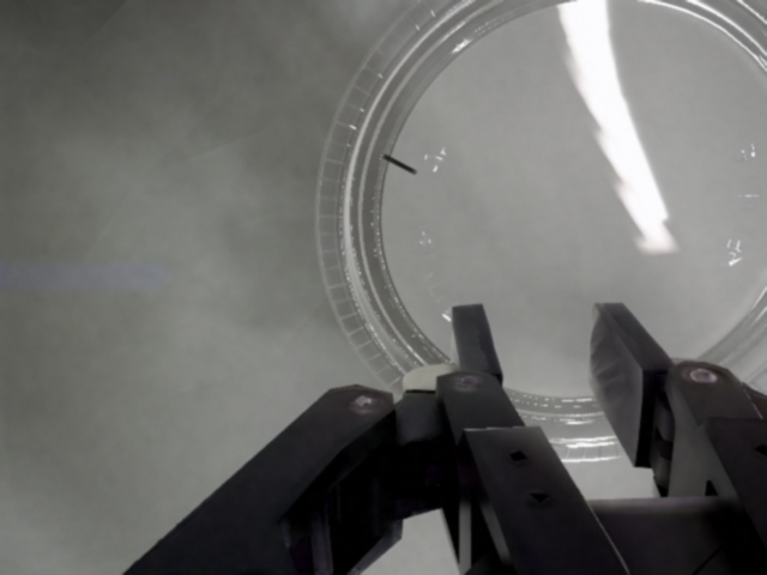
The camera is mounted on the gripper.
tool tip to the spot at (x=101, y=483), distance please
Report lengths in centimetres. -> About 12.6 centimeters
To get my fingers lined up with the spot at (x=295, y=242), which way and how far do I move sideways, in centimetres? -> Left 5.7 centimeters
Along the approach direction, how far must the gripper still advance to reach the spot at (x=295, y=242), in centimetres? -> About 1.0 centimeters
By how much should the gripper move forward to bring its tips level with the spot at (x=143, y=337), in centimetres? -> About 1.1 centimeters
I need to center on the spot at (x=143, y=337). Shift left or right? -> Left
